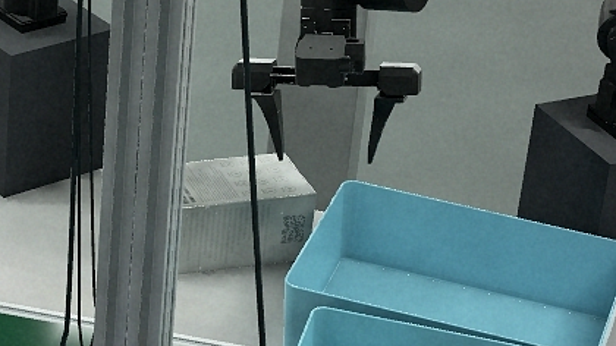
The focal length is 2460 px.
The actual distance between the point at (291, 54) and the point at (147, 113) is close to 1.17m.
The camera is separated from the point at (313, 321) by 2.38m.
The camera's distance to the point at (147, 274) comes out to 1.74m.
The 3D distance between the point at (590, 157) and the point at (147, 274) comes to 0.92m.
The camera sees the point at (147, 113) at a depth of 1.68m.
